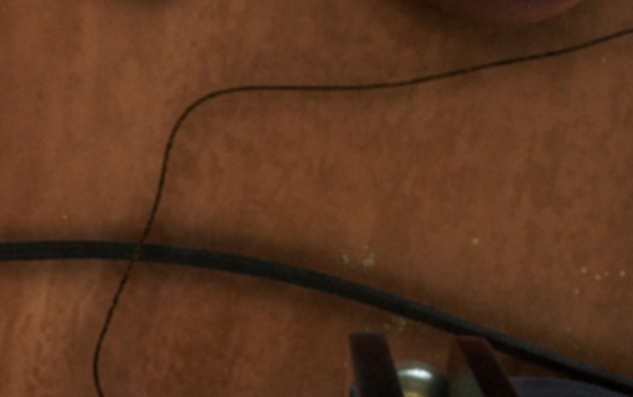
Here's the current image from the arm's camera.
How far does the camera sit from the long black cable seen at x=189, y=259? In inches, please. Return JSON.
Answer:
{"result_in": 9.8}
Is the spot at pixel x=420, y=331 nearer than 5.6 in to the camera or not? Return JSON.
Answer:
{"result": false}
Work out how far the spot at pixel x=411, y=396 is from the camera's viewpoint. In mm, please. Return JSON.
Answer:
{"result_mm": 163}
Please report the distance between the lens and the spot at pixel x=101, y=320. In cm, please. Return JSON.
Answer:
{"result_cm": 25.7}
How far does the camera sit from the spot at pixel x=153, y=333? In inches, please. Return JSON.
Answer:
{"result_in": 10.1}
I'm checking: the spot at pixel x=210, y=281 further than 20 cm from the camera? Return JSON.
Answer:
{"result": true}
